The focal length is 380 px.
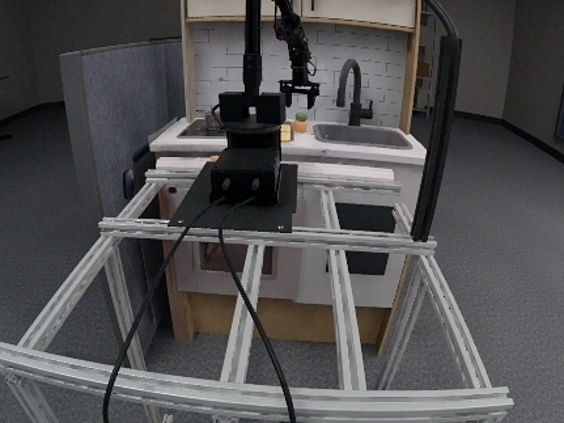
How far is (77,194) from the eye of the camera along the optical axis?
2113 millimetres

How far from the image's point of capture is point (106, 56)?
2.385 ft

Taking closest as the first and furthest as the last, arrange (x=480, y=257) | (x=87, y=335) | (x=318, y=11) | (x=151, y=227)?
(x=151, y=227) → (x=318, y=11) → (x=87, y=335) → (x=480, y=257)

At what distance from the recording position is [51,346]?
40.57 inches

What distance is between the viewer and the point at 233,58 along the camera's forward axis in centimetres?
100.6

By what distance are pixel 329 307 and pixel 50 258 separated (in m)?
1.24

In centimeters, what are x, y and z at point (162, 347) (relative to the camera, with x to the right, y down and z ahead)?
(-36.7, 42.4, 109.4)

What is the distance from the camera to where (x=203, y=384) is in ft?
0.87

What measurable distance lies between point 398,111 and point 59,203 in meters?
1.91

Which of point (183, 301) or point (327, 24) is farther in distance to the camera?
point (183, 301)

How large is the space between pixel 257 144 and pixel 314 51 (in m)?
0.53

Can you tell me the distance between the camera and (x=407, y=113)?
39.16 inches

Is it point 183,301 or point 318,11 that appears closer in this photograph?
point 318,11

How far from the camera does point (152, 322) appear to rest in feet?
3.67

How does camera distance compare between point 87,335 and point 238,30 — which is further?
point 87,335

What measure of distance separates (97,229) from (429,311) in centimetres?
115.9

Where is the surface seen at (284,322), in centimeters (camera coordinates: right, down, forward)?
(1.2, 34.0, 113.7)

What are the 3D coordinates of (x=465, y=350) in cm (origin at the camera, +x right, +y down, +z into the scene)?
(18.6, 13.2, 33.4)

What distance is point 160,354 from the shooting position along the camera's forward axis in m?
1.07

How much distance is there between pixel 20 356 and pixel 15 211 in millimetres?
2119

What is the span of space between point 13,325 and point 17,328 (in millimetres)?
27

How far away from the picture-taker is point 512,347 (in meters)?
1.15

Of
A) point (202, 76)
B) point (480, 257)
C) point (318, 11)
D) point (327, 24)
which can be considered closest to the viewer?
point (318, 11)
